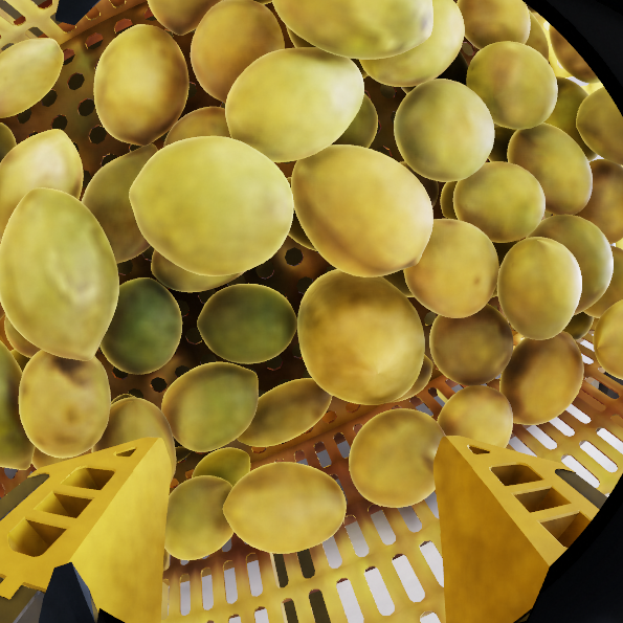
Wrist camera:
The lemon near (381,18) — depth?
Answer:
About 9.6 centimetres
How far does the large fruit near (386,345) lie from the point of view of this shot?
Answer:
About 17.0 centimetres
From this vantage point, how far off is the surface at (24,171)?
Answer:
About 13.1 centimetres
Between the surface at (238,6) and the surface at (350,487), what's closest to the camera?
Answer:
The surface at (238,6)
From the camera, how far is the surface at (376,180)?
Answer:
About 13.7 centimetres
